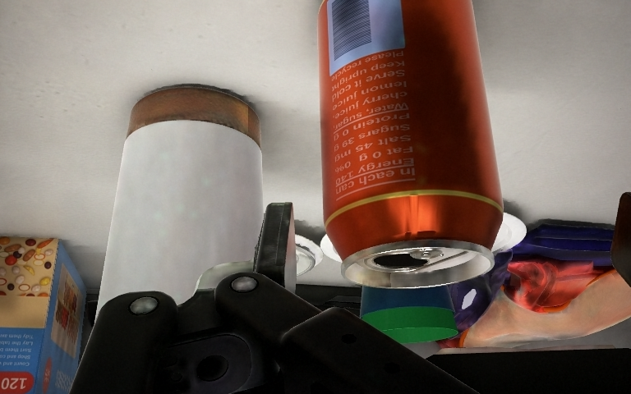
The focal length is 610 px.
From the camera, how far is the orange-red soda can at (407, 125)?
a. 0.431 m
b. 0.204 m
b
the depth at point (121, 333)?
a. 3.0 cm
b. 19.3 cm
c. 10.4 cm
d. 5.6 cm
c
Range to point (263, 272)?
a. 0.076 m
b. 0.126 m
b
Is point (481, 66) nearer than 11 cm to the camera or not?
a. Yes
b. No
b
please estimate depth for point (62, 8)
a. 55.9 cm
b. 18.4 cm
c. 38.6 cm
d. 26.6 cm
d
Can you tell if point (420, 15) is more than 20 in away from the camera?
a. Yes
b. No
b
